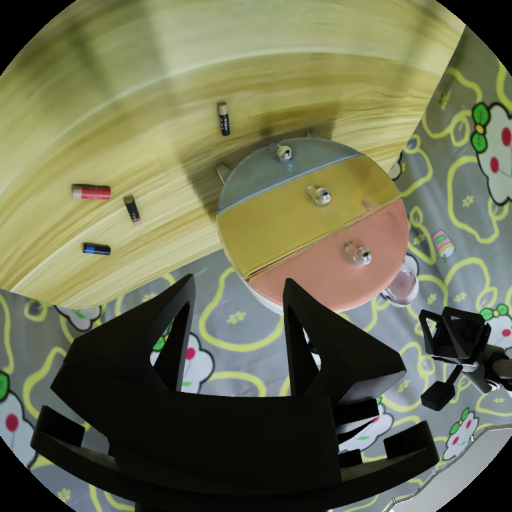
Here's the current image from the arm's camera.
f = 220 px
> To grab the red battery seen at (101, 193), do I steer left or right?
Easy: left.
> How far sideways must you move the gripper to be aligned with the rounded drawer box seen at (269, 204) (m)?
Just about 0.027 m to the right.
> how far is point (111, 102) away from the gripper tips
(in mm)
Roughly 202 mm.
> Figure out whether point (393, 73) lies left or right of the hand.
Right, as far as I can tell.
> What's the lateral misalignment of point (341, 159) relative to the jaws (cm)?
It's 12.5 cm to the right.
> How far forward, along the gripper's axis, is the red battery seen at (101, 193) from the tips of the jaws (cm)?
The red battery seen at (101, 193) is 12.4 cm ahead.
